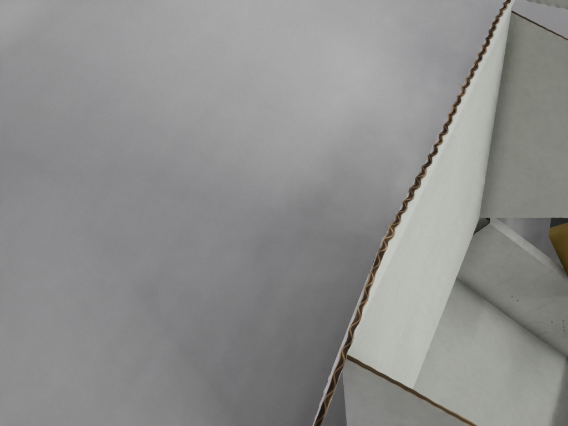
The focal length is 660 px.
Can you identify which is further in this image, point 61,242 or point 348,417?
point 61,242

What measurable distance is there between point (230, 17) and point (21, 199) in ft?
0.483

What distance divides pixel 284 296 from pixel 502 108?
112 mm

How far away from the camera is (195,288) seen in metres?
0.261

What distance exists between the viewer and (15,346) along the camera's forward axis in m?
0.225

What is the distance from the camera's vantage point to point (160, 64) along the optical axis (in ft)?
0.999

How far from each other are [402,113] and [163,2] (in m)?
0.136

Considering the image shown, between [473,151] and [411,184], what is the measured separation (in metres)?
0.116

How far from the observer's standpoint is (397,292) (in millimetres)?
162

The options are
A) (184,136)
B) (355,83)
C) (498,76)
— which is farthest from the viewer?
(355,83)

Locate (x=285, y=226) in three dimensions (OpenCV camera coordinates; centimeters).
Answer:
(0.1, 0.6, 29.1)

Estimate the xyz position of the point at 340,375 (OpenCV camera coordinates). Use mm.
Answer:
(23, 66, 268)

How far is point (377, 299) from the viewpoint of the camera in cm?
14.2

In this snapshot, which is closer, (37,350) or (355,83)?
(37,350)

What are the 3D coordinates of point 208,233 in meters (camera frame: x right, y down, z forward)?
(-0.031, 0.009, 0.274)

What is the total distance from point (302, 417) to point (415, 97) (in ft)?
0.629

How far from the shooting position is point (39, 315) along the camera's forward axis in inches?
9.15

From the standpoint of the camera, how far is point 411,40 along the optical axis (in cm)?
38.7

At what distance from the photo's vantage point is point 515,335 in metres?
0.312

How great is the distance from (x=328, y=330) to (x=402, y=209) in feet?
0.589

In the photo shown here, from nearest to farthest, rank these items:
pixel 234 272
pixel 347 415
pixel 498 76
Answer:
pixel 347 415, pixel 498 76, pixel 234 272

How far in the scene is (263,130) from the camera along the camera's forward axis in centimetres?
31.1

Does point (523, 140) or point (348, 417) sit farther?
point (523, 140)
